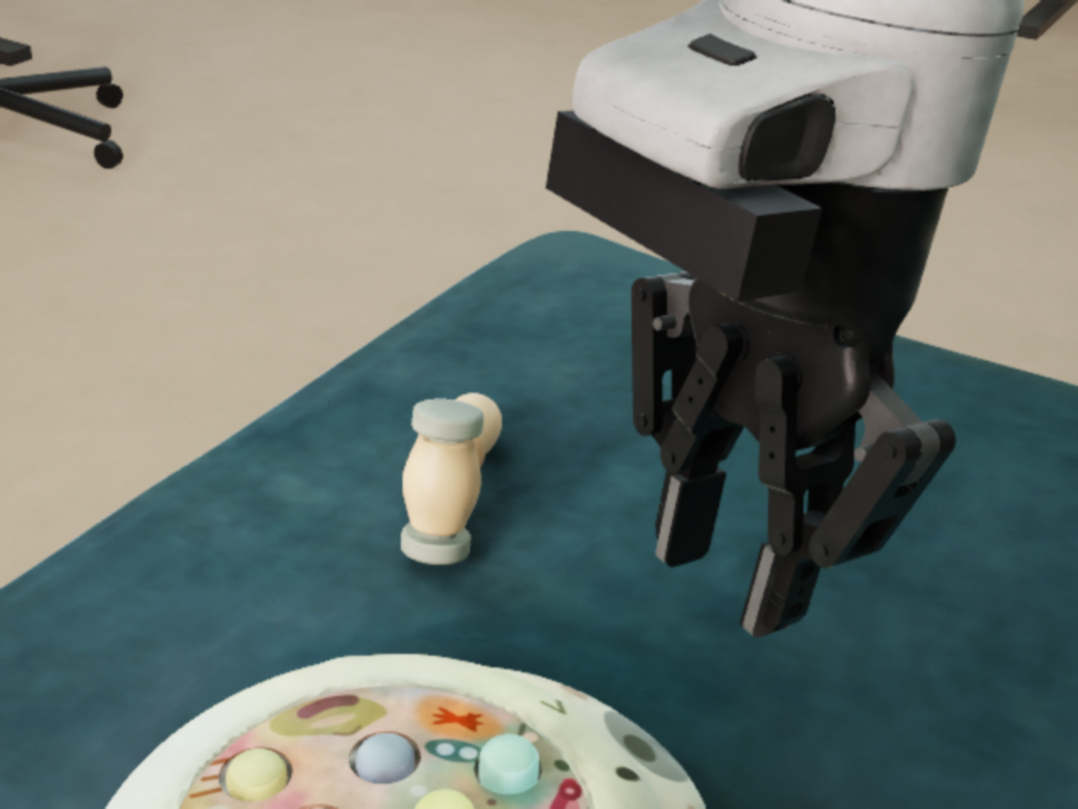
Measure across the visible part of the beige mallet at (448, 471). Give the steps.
True size ≈ 8.0 cm
Edge pixels: (434, 564), (461, 396)
Size in pixels = √((461 − 434)² + (564 − 396)²) = 170 px
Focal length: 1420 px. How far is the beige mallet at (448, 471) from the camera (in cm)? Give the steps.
Depth = focal length × true size / size in pixels = 1420 × 8.0 / 170 = 66.8 cm
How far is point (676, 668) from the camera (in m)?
0.624
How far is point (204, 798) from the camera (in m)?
0.487
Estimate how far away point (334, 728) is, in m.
0.517
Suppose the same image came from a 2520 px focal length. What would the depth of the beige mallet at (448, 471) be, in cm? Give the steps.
Depth = focal length × true size / size in pixels = 2520 × 8.0 / 170 = 118.6 cm
